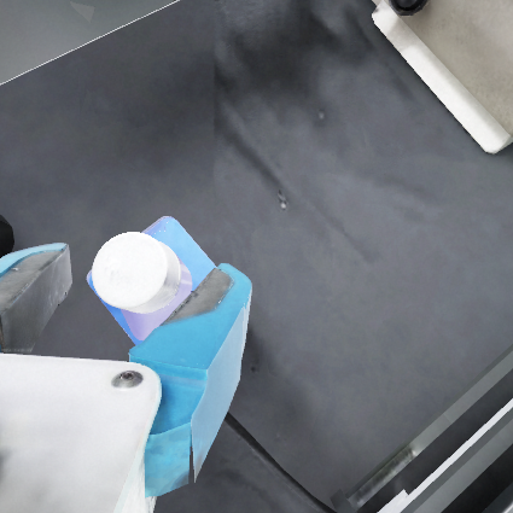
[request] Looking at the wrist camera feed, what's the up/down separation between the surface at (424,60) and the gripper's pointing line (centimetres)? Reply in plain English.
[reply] 11.4 cm up in the wrist view.
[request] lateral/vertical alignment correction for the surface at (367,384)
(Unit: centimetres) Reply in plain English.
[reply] That's 15.0 cm right and 17.1 cm down.
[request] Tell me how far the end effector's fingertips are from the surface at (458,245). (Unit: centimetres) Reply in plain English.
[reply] The surface at (458,245) is 33.0 cm away.
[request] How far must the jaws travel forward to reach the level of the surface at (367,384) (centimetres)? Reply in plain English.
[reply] About 11.8 cm along the axis.
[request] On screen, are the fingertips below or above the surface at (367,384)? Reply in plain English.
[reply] The fingertips appear above the surface at (367,384) in the picture.
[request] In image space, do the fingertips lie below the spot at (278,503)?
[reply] No.
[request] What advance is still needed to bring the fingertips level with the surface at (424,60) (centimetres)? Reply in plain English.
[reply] 32.8 cm forward.
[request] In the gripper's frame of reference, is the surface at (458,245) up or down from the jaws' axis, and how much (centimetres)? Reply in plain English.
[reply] Go 6.5 cm down.
